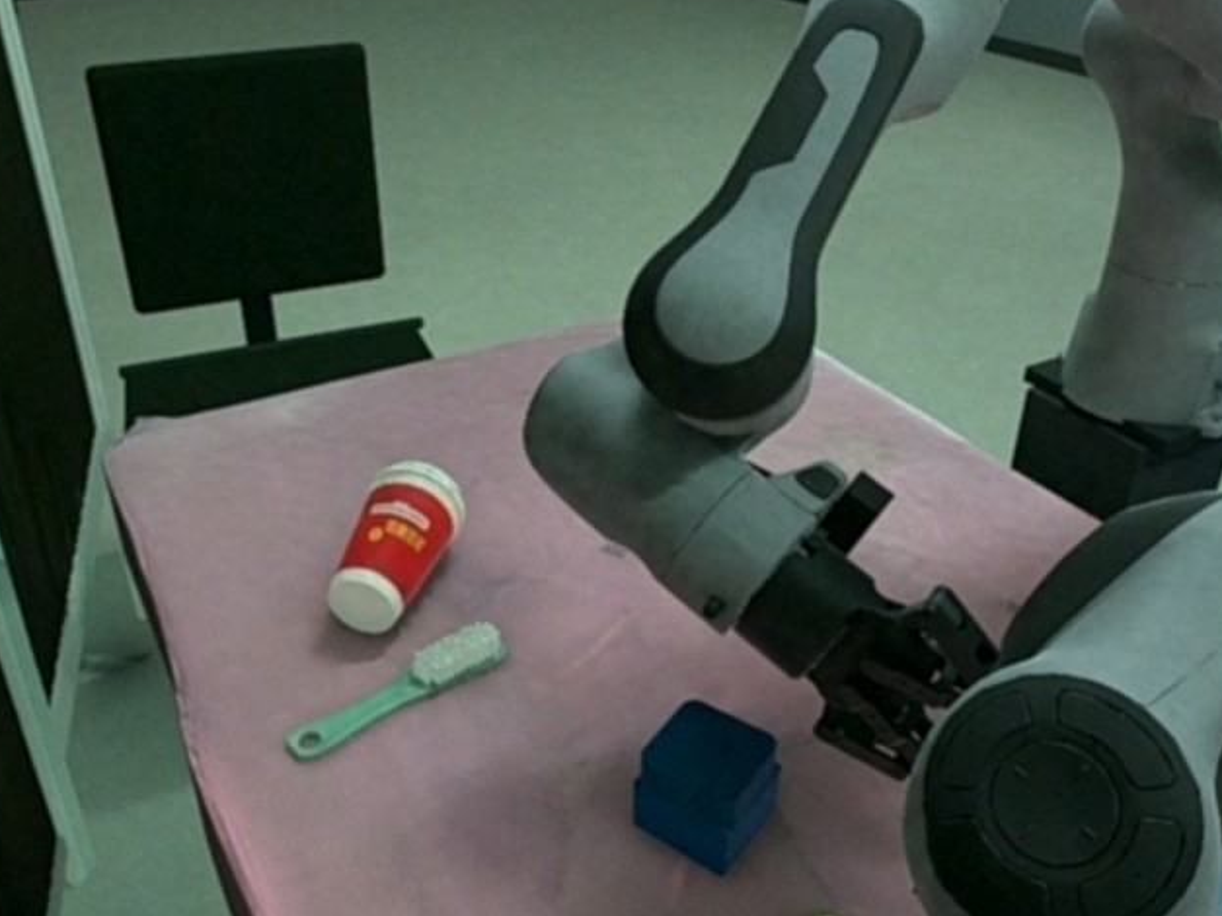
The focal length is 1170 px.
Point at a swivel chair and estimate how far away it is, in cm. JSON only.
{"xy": [264, 193], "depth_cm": 178.8}
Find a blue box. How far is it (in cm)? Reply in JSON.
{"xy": [725, 784], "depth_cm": 66.6}
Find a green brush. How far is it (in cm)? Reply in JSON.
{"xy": [427, 671], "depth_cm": 81.2}
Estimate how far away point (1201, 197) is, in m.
1.01
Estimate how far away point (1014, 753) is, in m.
0.31
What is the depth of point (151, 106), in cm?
167.1
